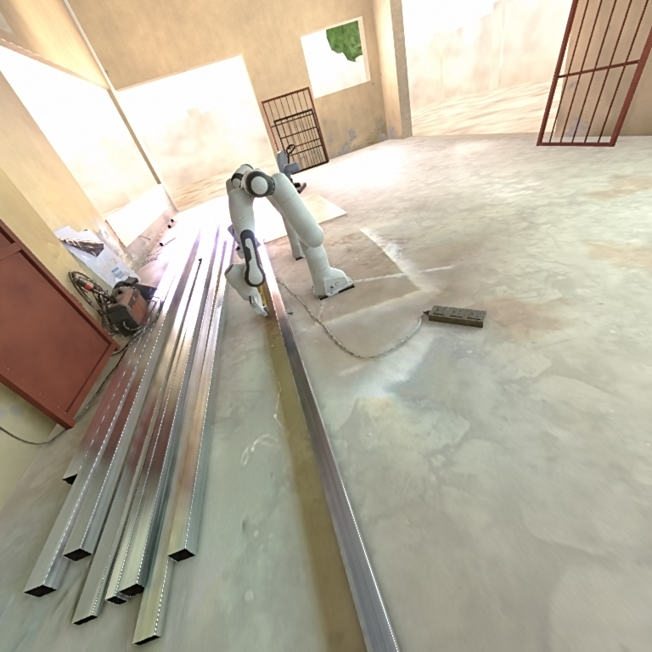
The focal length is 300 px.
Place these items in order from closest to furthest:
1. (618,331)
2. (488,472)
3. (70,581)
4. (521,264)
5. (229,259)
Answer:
1. (488,472)
2. (70,581)
3. (618,331)
4. (521,264)
5. (229,259)

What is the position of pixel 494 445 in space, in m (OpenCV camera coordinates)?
(0.441, 0.312, 0.781)

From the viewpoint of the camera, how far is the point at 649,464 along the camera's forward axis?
26.08 inches

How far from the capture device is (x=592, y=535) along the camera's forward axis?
59.5 centimetres

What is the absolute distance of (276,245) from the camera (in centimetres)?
253.5

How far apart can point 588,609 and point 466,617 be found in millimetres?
206

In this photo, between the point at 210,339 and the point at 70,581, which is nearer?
the point at 70,581

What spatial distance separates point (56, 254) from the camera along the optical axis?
1.711m

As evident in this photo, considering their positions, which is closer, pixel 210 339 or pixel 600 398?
pixel 600 398

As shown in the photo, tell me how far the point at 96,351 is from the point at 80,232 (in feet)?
4.344

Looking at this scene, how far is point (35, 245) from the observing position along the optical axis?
1.581m

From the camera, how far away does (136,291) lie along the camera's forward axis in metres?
1.973

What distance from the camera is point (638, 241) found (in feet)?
4.273

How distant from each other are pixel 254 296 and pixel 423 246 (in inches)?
41.33

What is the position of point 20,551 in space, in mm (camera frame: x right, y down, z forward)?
(-911, 673, 891)

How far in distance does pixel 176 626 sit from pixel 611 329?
1.450 meters

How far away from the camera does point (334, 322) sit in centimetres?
141.4

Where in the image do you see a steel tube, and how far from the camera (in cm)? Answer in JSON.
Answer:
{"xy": [183, 515], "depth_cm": 79.3}
